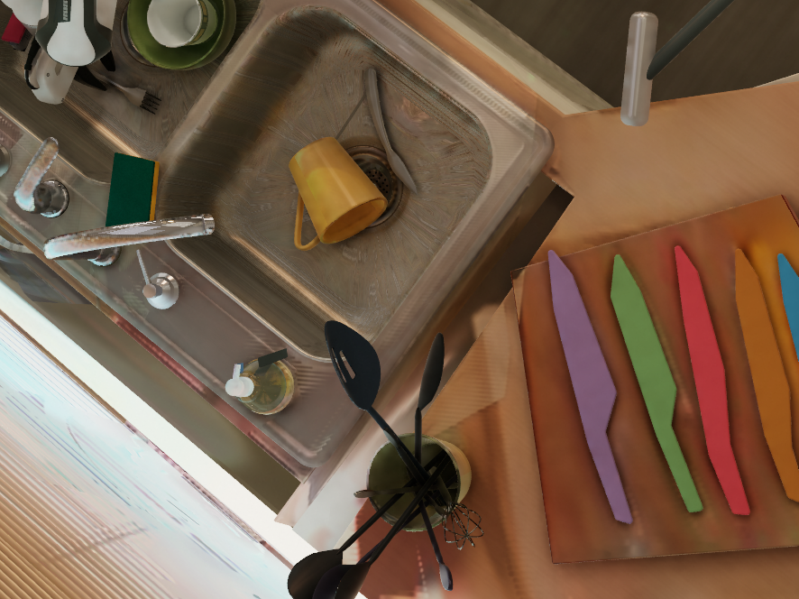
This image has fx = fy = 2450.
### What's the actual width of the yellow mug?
About 0.4 feet.

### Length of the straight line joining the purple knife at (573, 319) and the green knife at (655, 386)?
The distance is about 0.4 feet.

